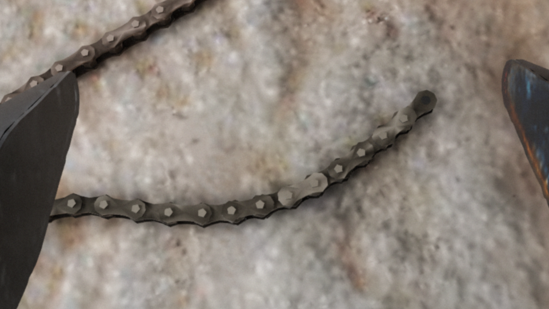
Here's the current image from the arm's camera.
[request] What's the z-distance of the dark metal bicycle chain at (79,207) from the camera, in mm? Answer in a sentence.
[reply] Looking through the camera, the dark metal bicycle chain at (79,207) is about 277 mm away.
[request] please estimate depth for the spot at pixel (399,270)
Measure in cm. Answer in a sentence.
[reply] Measured from the camera, the spot at pixel (399,270) is 27.6 cm away.
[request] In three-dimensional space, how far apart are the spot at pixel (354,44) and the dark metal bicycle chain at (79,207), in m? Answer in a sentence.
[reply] The estimated distance from the dark metal bicycle chain at (79,207) to the spot at pixel (354,44) is 0.133 m.
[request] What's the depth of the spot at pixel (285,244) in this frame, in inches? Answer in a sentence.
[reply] The spot at pixel (285,244) lies at roughly 11.0 in from the camera.
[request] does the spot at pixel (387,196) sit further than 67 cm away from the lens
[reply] No.
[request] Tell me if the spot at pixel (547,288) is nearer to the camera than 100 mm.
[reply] No.
